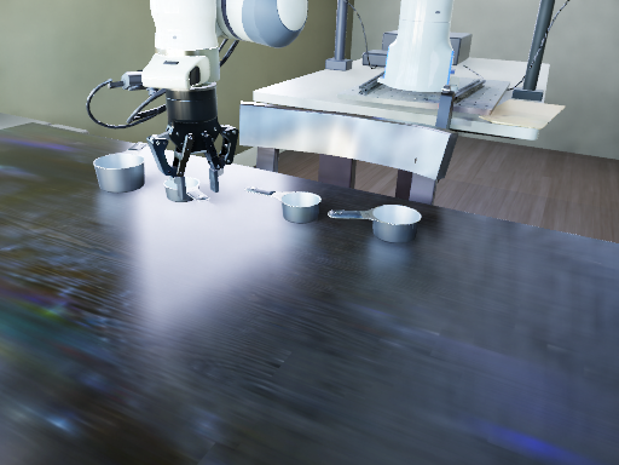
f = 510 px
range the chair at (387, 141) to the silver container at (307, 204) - 23 centimeters
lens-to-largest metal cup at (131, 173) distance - 89 centimeters
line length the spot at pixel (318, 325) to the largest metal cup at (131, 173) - 49 centimeters
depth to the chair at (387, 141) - 97 centimeters
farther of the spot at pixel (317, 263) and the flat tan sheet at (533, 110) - the flat tan sheet at (533, 110)
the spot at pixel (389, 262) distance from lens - 71 centimeters
